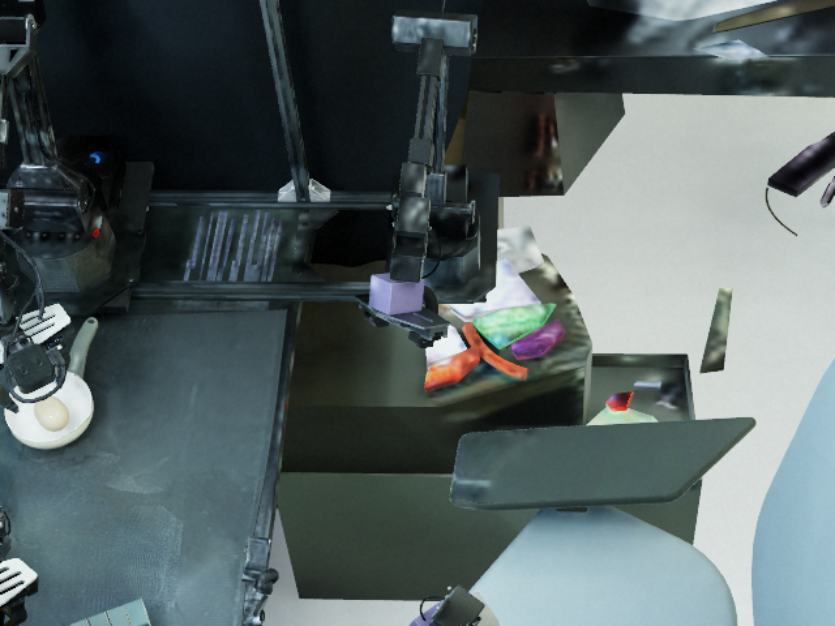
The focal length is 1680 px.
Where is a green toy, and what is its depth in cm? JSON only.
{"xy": [493, 326], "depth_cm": 248.8}
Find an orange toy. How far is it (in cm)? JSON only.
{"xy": [458, 369], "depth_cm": 244.0}
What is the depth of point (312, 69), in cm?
226.9
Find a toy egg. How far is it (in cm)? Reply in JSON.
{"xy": [46, 412], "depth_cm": 218.1}
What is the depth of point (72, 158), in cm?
240.6
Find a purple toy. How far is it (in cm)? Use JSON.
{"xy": [536, 338], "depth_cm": 247.1}
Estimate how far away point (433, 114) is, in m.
2.107
